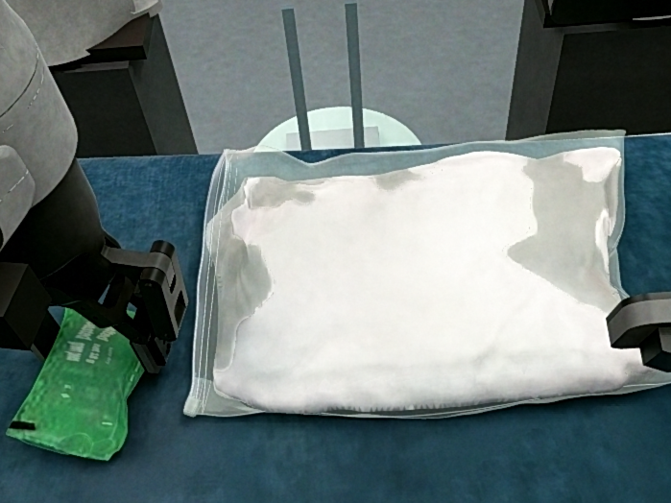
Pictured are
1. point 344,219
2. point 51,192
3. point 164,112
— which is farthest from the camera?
point 164,112

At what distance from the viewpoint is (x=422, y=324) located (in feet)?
1.475

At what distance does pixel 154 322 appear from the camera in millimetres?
421

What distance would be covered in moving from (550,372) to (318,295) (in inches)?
5.38

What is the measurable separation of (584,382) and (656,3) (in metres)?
0.263

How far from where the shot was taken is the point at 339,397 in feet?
1.448

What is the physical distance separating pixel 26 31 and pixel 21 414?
0.751ft

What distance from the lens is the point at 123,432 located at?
44.6cm

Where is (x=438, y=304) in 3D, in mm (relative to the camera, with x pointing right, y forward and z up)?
(58, 458, -30)

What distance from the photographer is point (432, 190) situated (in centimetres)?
51.1

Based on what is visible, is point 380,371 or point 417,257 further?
point 417,257

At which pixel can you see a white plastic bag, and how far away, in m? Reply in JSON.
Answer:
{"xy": [231, 273], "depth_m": 0.472}

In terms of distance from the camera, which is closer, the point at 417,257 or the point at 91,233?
the point at 91,233

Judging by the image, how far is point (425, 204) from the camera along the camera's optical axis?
0.504 metres

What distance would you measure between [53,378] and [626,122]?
1.782 ft

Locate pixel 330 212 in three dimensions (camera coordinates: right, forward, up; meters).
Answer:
(-0.003, 0.516, 0.025)

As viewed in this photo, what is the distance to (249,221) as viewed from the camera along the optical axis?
0.509 m

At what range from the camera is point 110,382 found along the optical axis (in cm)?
46.0
